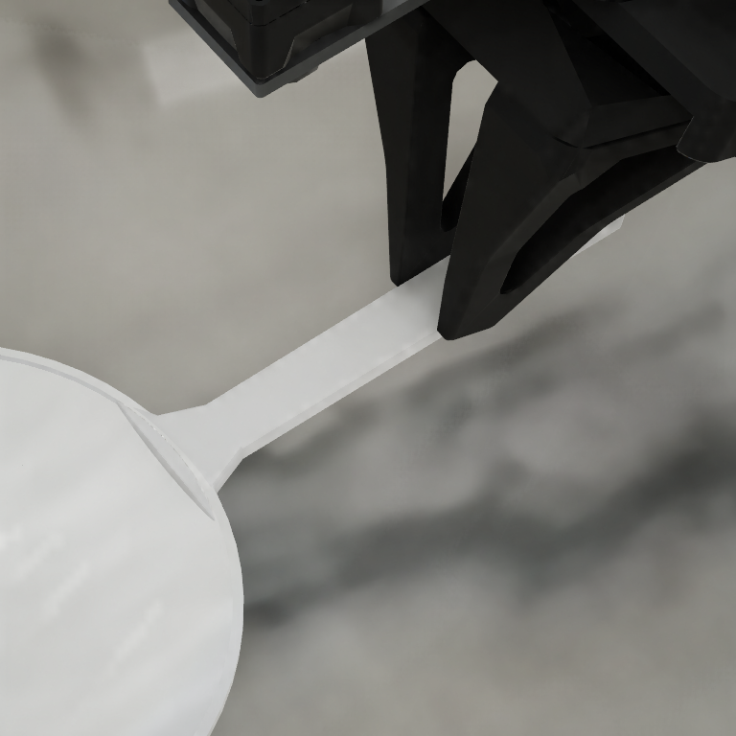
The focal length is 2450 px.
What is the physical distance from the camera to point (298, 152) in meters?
0.579

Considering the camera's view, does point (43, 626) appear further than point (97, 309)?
No

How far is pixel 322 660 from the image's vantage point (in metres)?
0.519

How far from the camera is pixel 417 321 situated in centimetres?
49.1

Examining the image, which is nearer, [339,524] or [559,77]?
[559,77]

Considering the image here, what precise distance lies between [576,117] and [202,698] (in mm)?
125

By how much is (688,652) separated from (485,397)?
74 mm

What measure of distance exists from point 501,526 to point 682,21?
0.156 metres

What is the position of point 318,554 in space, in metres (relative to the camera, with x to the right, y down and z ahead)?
(-0.011, 0.040, 0.531)

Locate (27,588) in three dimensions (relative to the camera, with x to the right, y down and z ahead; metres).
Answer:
(-0.067, 0.043, 0.480)

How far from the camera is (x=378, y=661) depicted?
519mm

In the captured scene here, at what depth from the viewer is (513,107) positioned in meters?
0.425

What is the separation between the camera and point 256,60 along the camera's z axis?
37.0 centimetres

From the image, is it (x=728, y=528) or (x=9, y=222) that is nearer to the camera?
(x=728, y=528)

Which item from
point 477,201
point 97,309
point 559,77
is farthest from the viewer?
point 97,309

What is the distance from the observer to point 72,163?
0.581 metres

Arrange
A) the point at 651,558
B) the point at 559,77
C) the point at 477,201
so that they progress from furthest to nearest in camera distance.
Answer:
the point at 651,558
the point at 477,201
the point at 559,77

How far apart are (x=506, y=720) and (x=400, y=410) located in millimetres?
76

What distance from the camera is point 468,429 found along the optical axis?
54.3cm

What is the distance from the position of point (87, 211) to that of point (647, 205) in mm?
130

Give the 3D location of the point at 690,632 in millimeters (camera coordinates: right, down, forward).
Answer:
(68, 56, 518)

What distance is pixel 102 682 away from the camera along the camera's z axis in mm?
465
